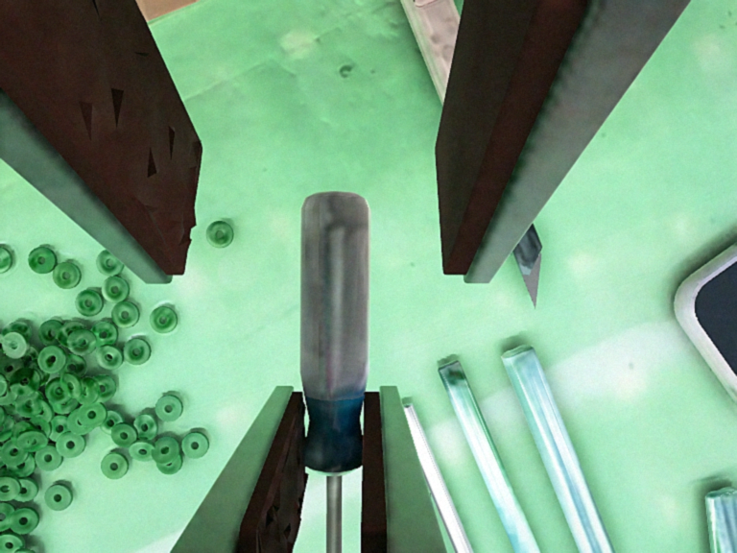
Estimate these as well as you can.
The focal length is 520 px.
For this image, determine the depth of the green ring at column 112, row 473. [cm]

19.4 cm

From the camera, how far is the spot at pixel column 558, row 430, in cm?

18.5 cm

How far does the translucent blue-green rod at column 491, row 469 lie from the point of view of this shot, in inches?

7.5 in

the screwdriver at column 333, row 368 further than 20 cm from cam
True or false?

False

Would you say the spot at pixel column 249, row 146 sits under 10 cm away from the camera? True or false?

False

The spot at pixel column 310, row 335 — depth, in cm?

9.2 cm

